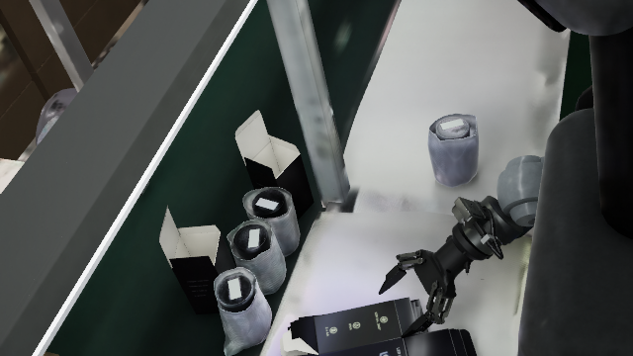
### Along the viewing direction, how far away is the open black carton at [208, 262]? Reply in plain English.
Approximately 1.27 m.

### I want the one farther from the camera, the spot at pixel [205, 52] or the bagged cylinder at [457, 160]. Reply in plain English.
The farther one is the bagged cylinder at [457, 160].

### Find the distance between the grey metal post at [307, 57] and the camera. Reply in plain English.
Roughly 1.24 m from the viewpoint.

